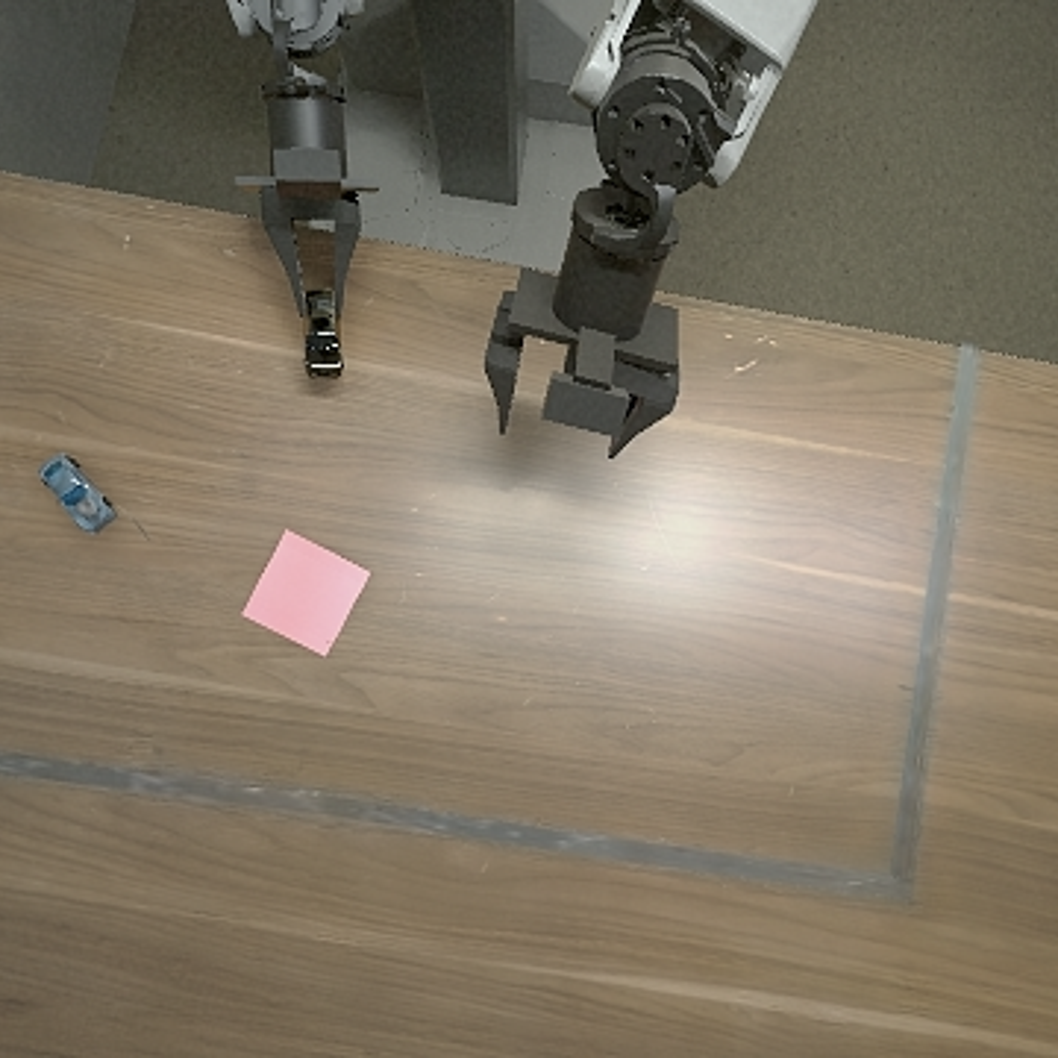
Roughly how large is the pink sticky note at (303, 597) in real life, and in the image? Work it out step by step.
True span ≈ 7.7 cm
Edges: (285, 635), (328, 549)
Apparent span = sqrt((328 - 285)^2 + (635 - 549)^2) = 96 px
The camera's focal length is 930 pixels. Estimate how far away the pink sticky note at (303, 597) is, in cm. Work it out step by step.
Distance from the camera = focal length * true span / apparent span = 930 * 7.7 / 96 = 74.6 cm
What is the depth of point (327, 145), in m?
0.688
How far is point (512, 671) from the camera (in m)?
0.759
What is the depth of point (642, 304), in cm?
53.6
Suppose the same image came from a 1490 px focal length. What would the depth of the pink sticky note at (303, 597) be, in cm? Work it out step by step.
Distance from the camera = focal length * true span / apparent span = 1490 * 7.7 / 96 = 119.5 cm
